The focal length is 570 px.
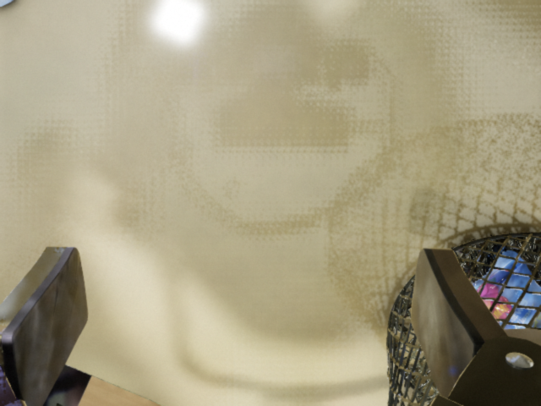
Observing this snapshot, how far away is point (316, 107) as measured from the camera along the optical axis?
0.844 ft

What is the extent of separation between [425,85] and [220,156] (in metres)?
0.098

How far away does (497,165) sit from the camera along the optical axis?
266 mm

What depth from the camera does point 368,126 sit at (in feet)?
0.853

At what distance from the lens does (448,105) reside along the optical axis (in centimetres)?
25.6

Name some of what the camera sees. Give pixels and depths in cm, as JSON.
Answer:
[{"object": "black mesh basket", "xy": [489, 244], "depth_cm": 27.5}]

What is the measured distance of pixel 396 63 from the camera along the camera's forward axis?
0.249 m

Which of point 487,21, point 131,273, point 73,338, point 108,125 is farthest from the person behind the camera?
point 131,273

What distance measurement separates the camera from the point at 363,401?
322 mm

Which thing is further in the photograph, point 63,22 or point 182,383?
point 182,383

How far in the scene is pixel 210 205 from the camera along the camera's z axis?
0.908 ft

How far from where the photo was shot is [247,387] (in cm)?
32.0

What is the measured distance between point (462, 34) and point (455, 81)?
0.066 ft

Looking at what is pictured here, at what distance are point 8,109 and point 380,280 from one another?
7.74 inches

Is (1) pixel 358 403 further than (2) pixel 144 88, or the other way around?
(1) pixel 358 403

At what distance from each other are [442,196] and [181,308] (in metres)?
0.144

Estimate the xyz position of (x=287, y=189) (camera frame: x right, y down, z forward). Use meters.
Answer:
(0.008, -0.007, 0.273)

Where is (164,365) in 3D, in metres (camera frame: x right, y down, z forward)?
(-0.058, 0.090, 0.315)
